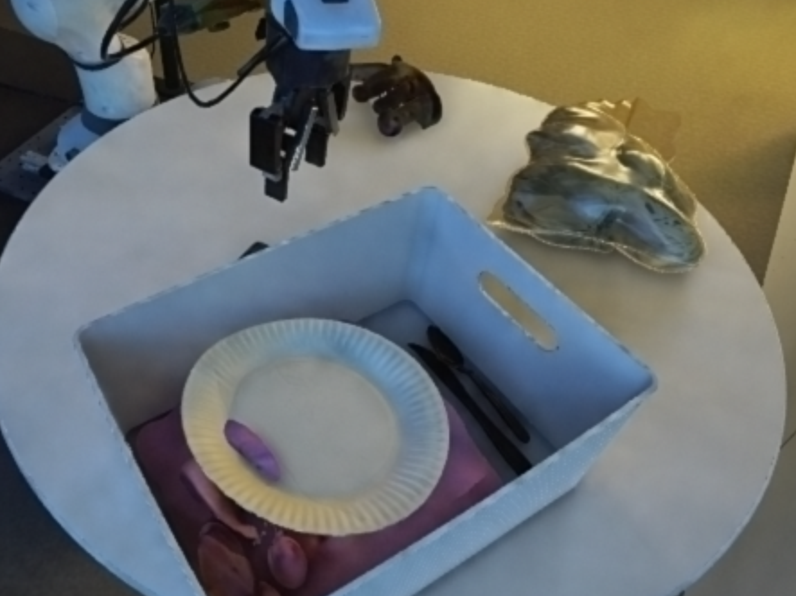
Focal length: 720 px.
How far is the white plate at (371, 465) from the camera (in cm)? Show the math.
Actual size ≈ 22.0 cm
Opposite edges: (183, 426), (449, 426)
Apparent size = 449 − 183 = 266 px
Depth = focal length × actual size / apparent size = 720 × 22.0 / 266 = 59.5 cm
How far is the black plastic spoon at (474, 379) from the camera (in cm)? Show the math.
Actual size ≈ 15.1 cm
Opposite edges: (426, 330), (530, 436)
Apparent size = √((530 − 426)² + (436 − 330)²) = 148 px
Depth = focal length × actual size / apparent size = 720 × 15.1 / 148 = 73.5 cm
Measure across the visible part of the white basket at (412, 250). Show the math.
Actual size ≈ 41.6 cm
Opposite edges: (156, 519), (569, 299)
Apparent size = √((569 − 156)² + (519 − 299)²) = 468 px
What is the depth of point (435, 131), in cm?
106.3
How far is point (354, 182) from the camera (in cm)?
97.9
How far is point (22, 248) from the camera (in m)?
0.878
